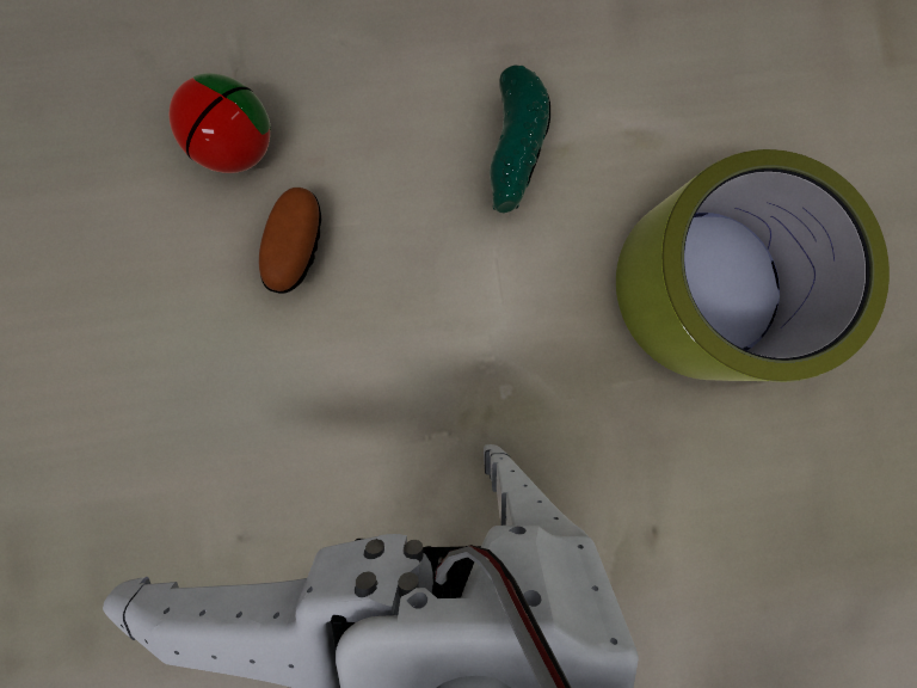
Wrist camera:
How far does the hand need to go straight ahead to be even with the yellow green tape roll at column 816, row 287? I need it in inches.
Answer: That'd be 1.4 in.
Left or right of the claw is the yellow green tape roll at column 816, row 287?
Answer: Pretty sure it's right.
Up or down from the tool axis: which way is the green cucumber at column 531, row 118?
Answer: The gripper should go up.
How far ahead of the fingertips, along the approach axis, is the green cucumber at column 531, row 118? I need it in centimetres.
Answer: 5.6 cm or so.
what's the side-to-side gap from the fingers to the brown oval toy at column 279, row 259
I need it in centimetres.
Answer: Close to 7.8 cm left.
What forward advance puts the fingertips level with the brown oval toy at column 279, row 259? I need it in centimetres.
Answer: Still 2.7 cm.
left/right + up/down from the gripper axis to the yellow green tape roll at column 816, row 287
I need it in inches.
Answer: The gripper should go 6.8 in right and 2.7 in up.
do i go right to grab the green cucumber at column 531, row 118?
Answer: Yep.
